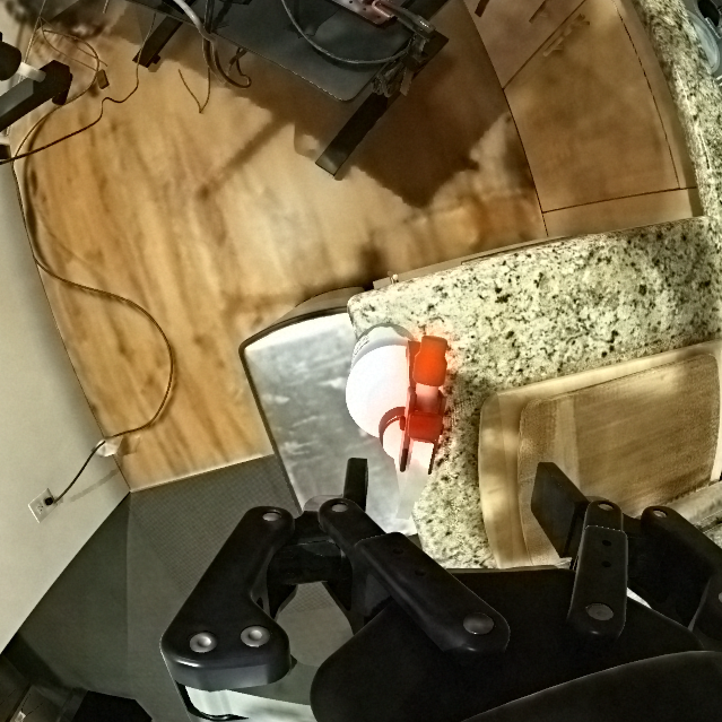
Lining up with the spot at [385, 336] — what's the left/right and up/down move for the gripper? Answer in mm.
21 mm to the left; 25 mm up
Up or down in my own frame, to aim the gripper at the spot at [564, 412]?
down
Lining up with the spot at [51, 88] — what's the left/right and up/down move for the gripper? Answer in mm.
252 mm to the left; 234 mm up
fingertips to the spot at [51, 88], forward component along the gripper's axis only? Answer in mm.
roughly 72 mm
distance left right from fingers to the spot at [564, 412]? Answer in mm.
211 mm to the right
